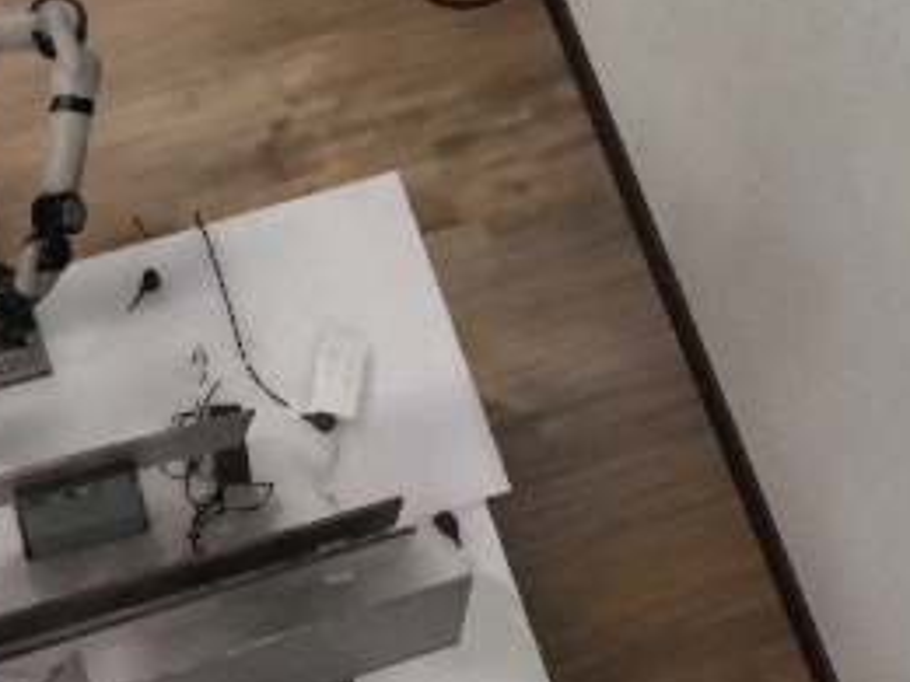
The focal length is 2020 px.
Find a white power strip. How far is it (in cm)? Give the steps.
Pixel: (341, 382)
Endpoints: (332, 412), (347, 336)
Span in the image = √((347 − 332)² + (412 − 336)²) = 77 px
Actual span ≈ 13.3 cm
Distance = focal length × actual span ÷ span in the image = 2020 × 13.3 ÷ 77 = 348.9 cm
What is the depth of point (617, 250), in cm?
438.9
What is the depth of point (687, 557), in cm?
421.0
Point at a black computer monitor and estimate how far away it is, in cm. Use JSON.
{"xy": [54, 515], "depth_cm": 314.8}
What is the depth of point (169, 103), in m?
4.391
